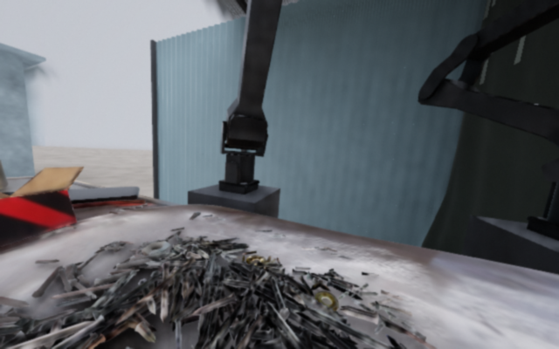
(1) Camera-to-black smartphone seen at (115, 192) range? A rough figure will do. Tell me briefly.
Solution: Maybe 0.25 m.
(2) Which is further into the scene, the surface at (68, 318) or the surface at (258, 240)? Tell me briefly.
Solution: The surface at (258, 240), I'd say.
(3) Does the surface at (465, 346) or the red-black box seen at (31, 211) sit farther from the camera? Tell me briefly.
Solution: The red-black box seen at (31, 211) is more distant.
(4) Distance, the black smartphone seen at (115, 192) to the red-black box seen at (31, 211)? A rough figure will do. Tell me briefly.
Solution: Around 0.13 m, point to point.
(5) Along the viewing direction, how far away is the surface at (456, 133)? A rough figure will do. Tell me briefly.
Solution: Depth: 1.00 m.
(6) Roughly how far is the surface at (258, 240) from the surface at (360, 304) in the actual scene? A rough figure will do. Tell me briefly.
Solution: Roughly 0.09 m in a straight line.
